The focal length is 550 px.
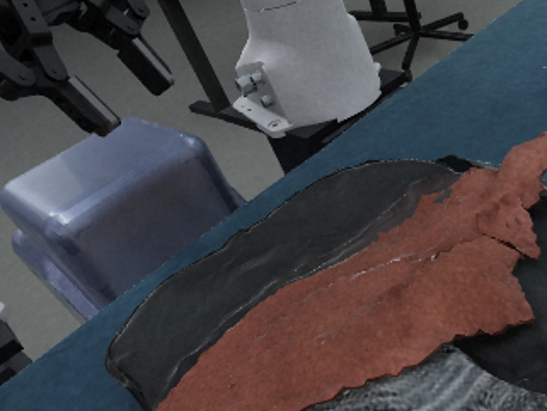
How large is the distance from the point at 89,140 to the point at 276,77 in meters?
0.305

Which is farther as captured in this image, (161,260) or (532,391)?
(161,260)

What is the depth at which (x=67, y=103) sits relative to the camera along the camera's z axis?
39.3cm

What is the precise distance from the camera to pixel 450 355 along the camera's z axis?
10.78 inches

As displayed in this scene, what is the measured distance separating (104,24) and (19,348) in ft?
0.952

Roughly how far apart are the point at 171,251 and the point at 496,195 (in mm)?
491

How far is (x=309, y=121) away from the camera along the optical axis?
67.5cm

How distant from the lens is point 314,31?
0.628 m

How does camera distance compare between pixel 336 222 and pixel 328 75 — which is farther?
pixel 328 75

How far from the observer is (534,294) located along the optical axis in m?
0.280

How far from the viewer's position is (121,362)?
16.06 inches

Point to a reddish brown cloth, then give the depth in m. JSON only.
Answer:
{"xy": [447, 249], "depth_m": 0.331}

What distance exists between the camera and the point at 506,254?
0.980ft

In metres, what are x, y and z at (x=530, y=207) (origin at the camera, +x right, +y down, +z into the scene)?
(0.161, 0.001, 0.313)

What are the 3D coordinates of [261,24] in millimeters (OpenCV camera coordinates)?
(-2, -200, 642)

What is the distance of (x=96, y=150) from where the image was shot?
0.799 metres

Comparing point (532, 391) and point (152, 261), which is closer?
point (532, 391)

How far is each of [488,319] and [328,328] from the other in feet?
0.306
